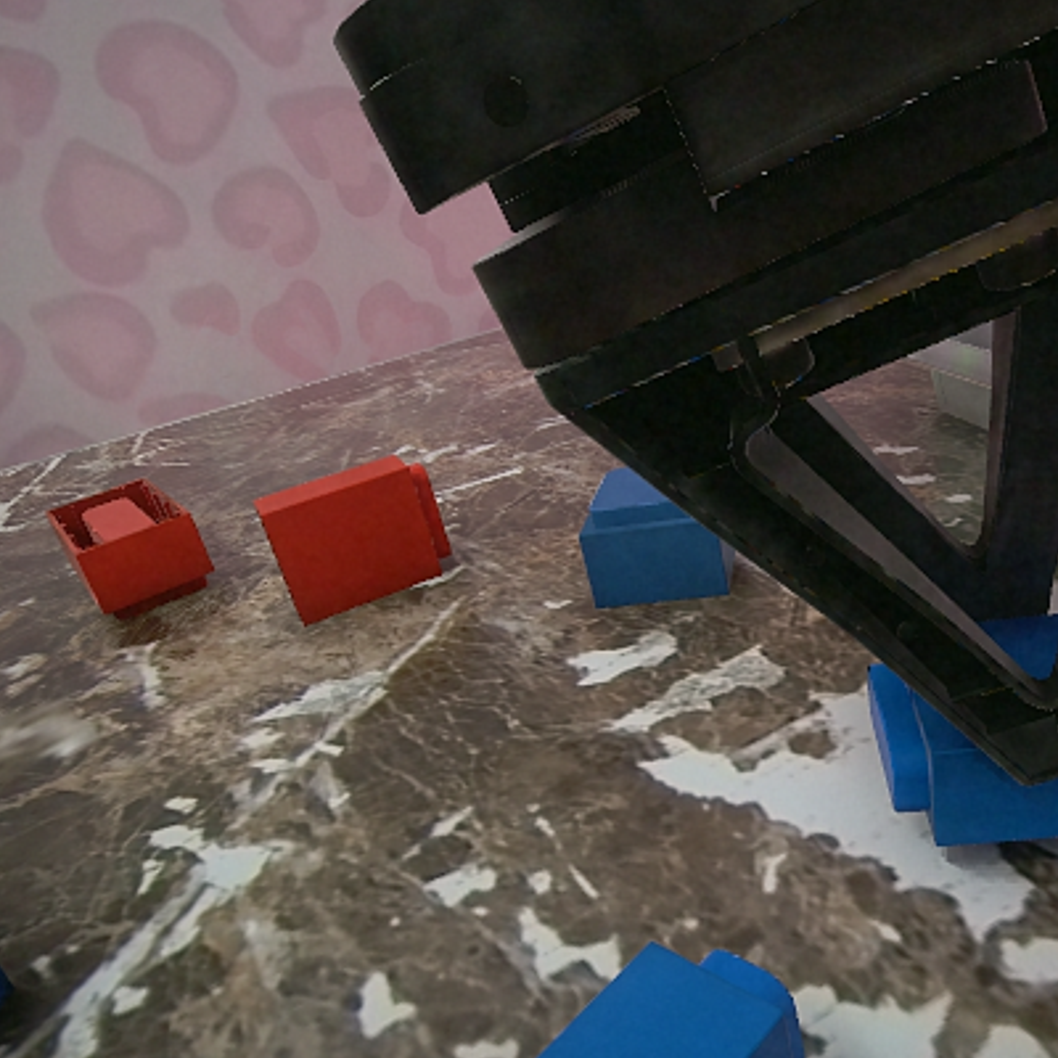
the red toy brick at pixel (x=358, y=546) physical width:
4 centimetres
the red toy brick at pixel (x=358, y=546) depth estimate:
26 centimetres
